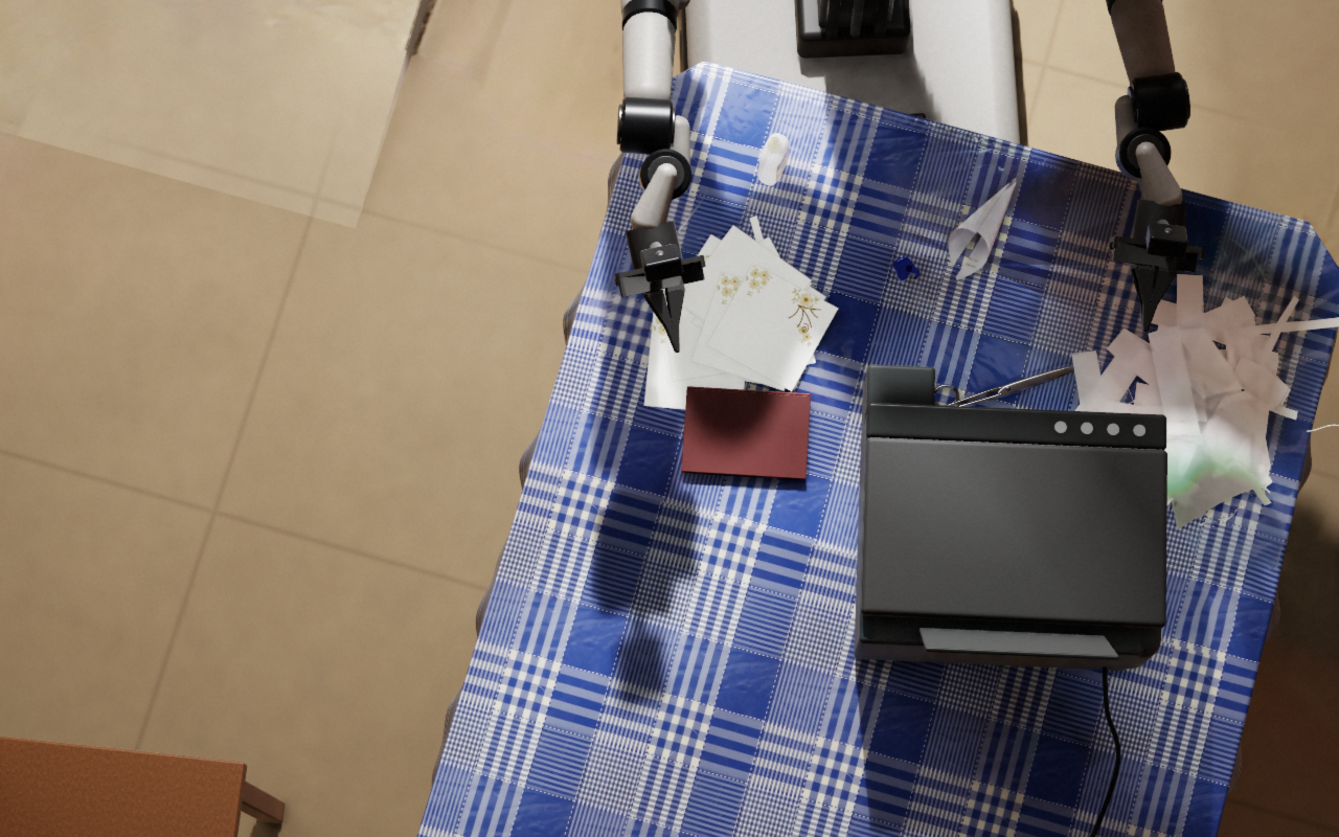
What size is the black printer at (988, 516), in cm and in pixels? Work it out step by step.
Real size: about 34.9 cm
Edges: (859, 511), (1166, 524)
Size in the image = sqrt((1166 - 859)^2 + (524 - 511)^2) = 307 px
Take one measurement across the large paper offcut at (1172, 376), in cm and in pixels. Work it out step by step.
Real size: about 13.4 cm
Edges: (1163, 328), (1184, 435)
Size in the image = sqrt((1184 - 1163)^2 + (435 - 328)^2) = 109 px
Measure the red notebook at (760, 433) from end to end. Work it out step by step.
Real size: about 15.0 cm
Edges: (684, 429), (808, 437)
Size in the image = sqrt((808 - 684)^2 + (437 - 429)^2) = 124 px
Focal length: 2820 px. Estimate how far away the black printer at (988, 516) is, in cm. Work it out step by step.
Distance from the camera = focal length * real size / size in the image = 2820 * 34.9 / 307 = 320.6 cm
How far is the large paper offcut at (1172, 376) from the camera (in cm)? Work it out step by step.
Distance from the camera = focal length * real size / size in the image = 2820 * 13.4 / 109 = 346.7 cm
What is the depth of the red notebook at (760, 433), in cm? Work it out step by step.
Distance from the camera = focal length * real size / size in the image = 2820 * 15.0 / 124 = 341.1 cm
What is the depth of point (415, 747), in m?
4.069
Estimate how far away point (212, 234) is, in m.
4.243
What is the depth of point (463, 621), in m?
4.108
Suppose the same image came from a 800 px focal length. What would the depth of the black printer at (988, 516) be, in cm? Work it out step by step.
Distance from the camera = focal length * real size / size in the image = 800 * 34.9 / 307 = 90.9 cm
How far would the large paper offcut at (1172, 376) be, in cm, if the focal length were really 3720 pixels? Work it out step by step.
Distance from the camera = focal length * real size / size in the image = 3720 * 13.4 / 109 = 457.3 cm
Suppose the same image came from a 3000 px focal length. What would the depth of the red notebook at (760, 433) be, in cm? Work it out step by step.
Distance from the camera = focal length * real size / size in the image = 3000 * 15.0 / 124 = 362.9 cm
